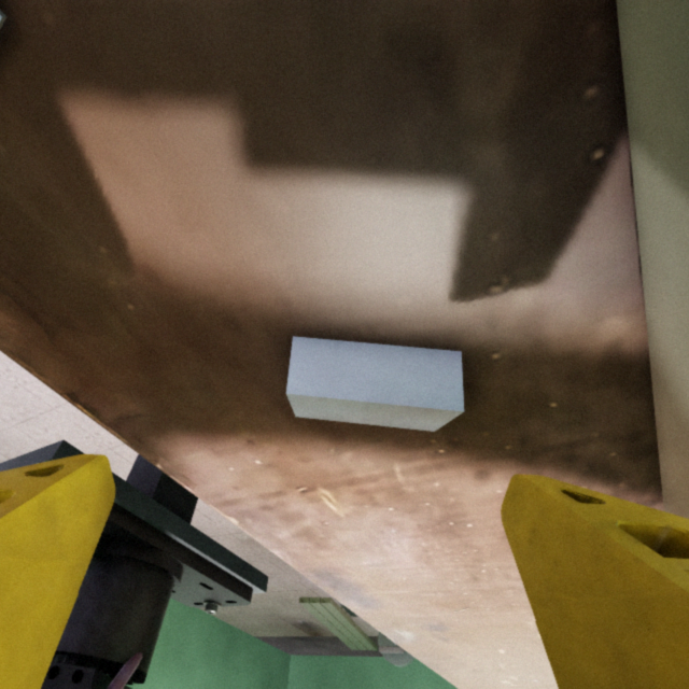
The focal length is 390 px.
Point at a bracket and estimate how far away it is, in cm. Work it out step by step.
Position in the image: (323, 378)
Endpoints: (288, 377), (462, 392)
Apparent span = √((462 - 288)² + (392 - 377)²) = 175 px
True span ≈ 5.5 cm
Distance = focal length × true span / apparent span = 390 × 5.5 / 175 = 12.3 cm
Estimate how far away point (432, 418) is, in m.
0.14
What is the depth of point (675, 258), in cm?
8.5
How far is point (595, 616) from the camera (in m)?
0.06
